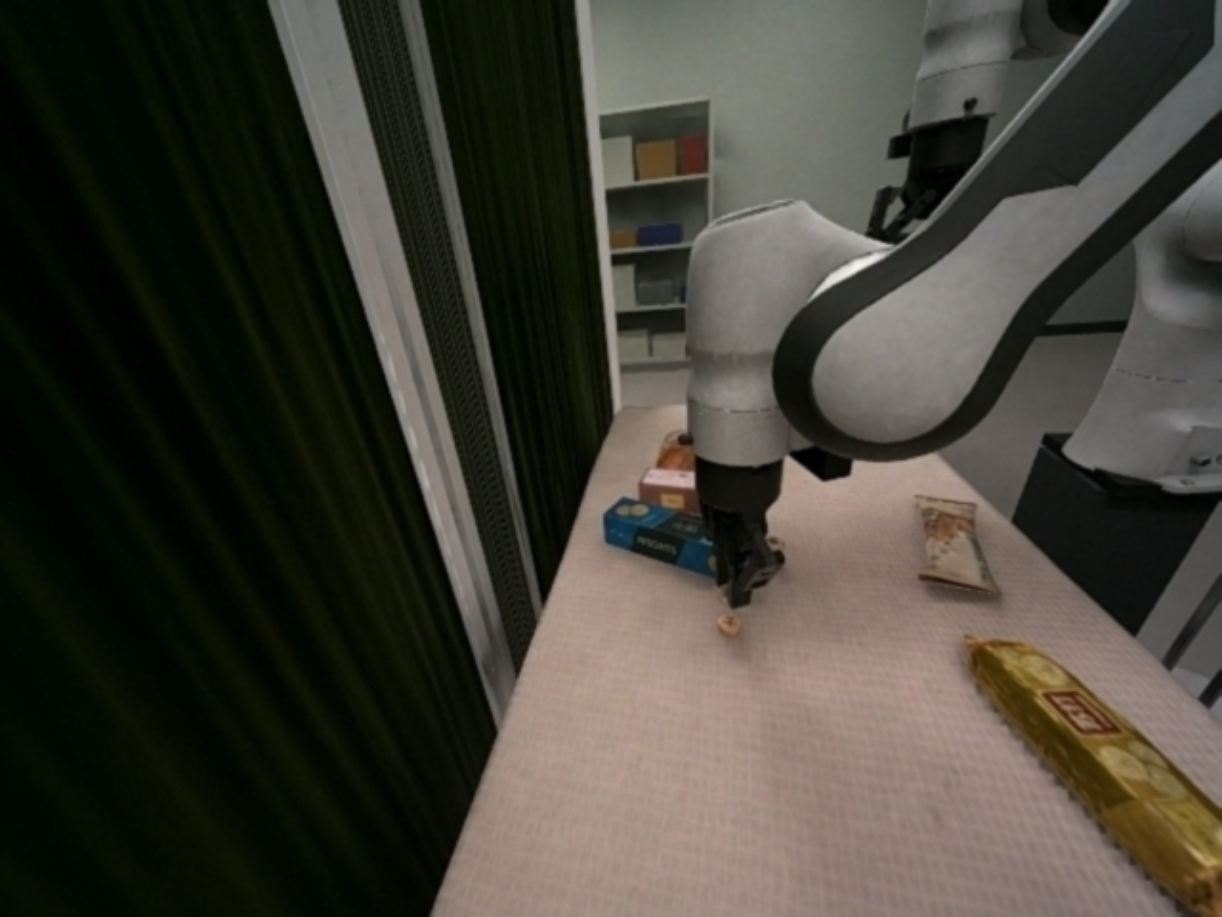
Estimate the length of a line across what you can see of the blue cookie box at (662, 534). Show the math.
True size ≈ 7.1 cm
Edge pixels: (655, 559), (671, 508)
Size in pixels = sqrt((671 - 655)^2 + (559 - 508)^2) = 53 px
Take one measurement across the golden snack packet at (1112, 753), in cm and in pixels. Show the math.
True size ≈ 6.3 cm
Edge pixels: (1075, 794), (1136, 729)
Size in pixels = sqrt((1136 - 1075)^2 + (794 - 729)^2) = 89 px
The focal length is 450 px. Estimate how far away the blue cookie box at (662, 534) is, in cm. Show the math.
Depth = focal length * true size / size in pixels = 450 * 7.1 / 53 = 60.3 cm
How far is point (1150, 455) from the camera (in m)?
0.617
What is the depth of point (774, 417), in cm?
33.4
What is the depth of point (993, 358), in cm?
19.3
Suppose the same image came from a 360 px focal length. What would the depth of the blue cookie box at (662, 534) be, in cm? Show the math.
Depth = focal length * true size / size in pixels = 360 * 7.1 / 53 = 48.2 cm
